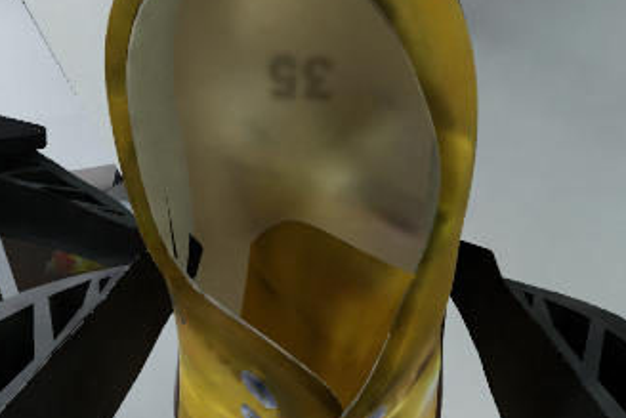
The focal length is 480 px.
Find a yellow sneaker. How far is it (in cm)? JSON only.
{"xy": [271, 119], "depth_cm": 10.7}
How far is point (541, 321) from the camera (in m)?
0.081
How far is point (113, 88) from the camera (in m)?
0.062
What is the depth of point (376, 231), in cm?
12.1
